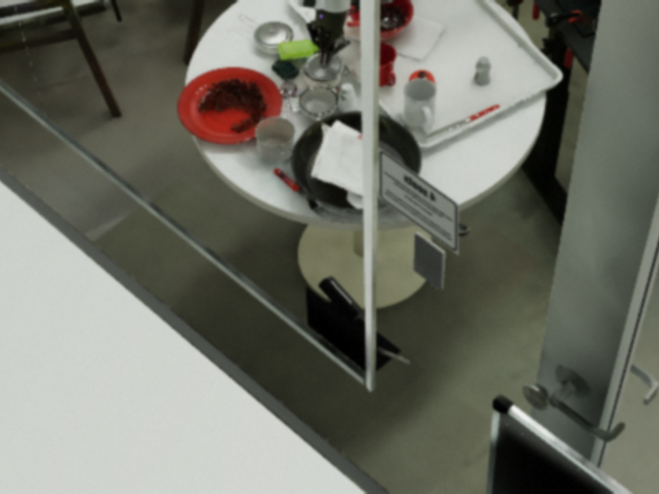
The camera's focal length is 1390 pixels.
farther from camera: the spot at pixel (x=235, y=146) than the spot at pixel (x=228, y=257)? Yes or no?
no
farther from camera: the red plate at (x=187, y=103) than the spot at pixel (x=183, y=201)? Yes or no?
no
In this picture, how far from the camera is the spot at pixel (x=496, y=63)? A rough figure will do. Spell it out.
three hundred fifty-five centimetres
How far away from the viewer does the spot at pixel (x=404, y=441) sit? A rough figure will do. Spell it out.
three hundred seventy-three centimetres
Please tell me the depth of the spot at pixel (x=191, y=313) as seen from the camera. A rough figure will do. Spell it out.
four hundred centimetres
